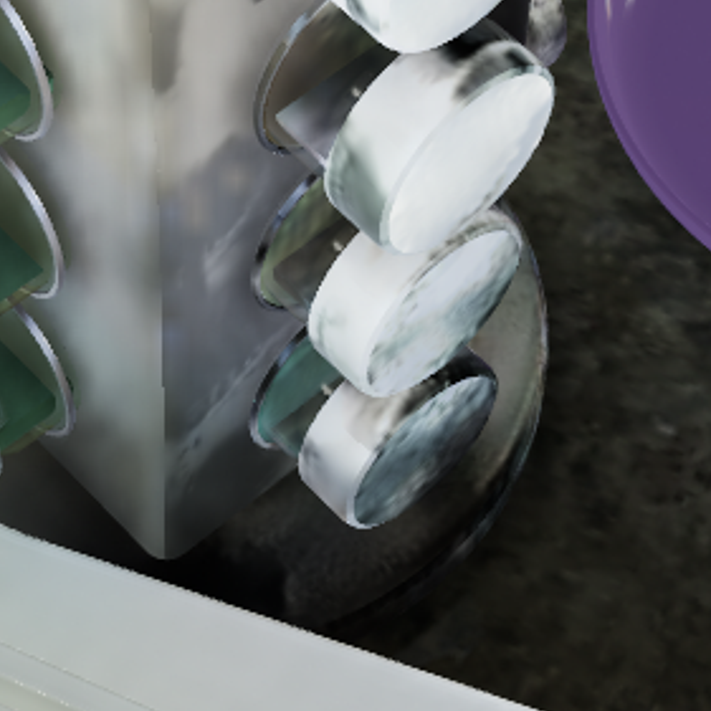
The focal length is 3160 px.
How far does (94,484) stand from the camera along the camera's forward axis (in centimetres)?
72.8

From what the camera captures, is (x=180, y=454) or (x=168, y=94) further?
(x=180, y=454)

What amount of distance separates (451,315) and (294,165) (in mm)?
46

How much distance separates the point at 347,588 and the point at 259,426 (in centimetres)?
5.2

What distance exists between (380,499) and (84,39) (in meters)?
0.15

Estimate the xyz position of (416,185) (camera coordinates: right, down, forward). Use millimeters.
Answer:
(11, -31, 588)

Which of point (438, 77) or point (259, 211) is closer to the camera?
point (438, 77)

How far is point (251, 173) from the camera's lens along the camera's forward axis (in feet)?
2.04

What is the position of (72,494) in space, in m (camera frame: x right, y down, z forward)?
(-0.066, 0.032, 0.738)

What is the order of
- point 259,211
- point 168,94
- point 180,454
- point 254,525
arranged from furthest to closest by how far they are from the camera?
point 254,525 > point 180,454 > point 259,211 > point 168,94

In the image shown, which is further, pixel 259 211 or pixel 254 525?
pixel 254 525

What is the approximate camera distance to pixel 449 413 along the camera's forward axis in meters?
0.69

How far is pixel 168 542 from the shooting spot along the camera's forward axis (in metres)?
0.72

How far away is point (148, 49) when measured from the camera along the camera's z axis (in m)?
0.57

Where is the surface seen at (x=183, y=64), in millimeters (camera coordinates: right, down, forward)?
(-31, -53, 576)

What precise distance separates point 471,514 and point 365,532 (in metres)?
0.03

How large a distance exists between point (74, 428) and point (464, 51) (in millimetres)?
173

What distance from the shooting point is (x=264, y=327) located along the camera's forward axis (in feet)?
2.21

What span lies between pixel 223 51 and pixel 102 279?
82 mm

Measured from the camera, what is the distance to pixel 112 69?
582 millimetres

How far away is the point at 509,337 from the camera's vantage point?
76.9cm

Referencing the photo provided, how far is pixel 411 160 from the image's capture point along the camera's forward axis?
1.903 ft

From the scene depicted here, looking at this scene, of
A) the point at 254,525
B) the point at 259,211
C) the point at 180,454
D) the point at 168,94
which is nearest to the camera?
the point at 168,94
